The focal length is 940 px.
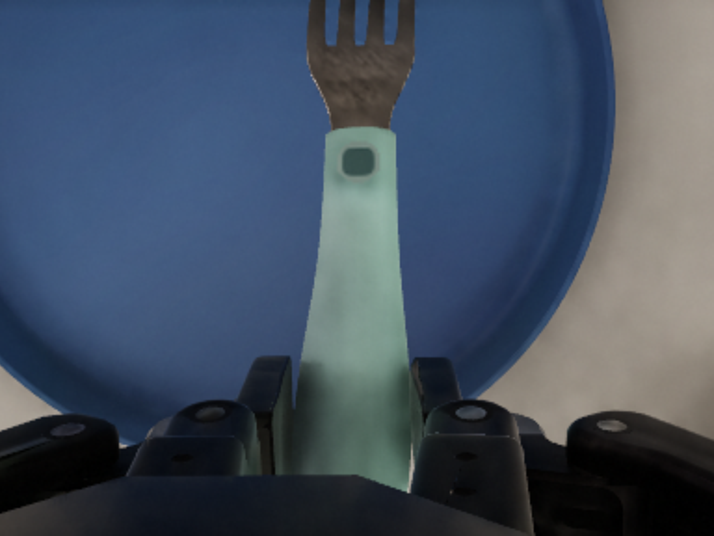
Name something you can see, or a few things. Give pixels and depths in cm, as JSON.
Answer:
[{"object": "fork", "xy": [344, 412], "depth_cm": 17.1}]

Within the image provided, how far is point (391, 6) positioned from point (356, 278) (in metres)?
0.171

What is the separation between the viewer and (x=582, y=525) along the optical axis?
121 millimetres

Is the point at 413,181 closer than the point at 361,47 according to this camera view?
No

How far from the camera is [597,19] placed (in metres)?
0.306

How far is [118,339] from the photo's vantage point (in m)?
0.348

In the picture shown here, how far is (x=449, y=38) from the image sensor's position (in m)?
0.325

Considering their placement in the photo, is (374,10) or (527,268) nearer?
(374,10)

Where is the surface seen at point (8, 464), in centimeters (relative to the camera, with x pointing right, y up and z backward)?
(-4.2, -2.4, -11.6)

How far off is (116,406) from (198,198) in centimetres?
8.2

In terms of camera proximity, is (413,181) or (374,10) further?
(413,181)

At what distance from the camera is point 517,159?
33.4 centimetres

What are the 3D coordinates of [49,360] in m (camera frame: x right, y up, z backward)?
(-0.111, -0.033, -0.343)

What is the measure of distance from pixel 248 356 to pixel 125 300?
0.161 feet

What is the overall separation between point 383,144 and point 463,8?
153 mm

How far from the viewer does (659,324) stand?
35.3 centimetres

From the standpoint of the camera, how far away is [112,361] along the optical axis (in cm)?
35.0

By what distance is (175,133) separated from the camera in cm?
33.2
